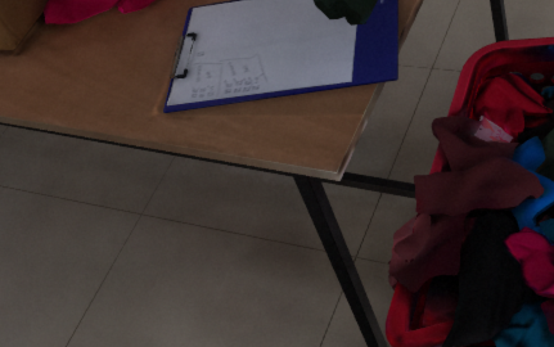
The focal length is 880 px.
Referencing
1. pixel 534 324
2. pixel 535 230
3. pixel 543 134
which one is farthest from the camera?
pixel 543 134

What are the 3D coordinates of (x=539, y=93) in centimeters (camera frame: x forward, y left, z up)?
(110.4, -33.3, 10.2)

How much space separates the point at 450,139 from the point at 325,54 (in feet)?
1.102

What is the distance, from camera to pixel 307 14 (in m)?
1.345

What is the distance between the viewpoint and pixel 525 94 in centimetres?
108.9

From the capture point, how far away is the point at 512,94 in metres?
1.077

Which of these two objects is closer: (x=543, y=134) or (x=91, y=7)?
(x=543, y=134)

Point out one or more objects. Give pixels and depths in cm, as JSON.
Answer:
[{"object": "maroon garment", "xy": [512, 186], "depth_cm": 93.4}]

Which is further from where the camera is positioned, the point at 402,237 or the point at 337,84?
the point at 337,84

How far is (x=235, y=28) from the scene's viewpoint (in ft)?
4.510

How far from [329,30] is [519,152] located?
15.94 inches

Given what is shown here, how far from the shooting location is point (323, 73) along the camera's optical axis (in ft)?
4.107

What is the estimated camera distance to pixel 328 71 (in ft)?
4.108

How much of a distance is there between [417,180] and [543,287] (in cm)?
22.1

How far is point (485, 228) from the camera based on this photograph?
903 millimetres

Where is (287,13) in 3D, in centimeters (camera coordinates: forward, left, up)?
(136.1, -1.6, 24.9)

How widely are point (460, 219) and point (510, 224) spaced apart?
5.2 centimetres

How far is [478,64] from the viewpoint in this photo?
3.573 ft
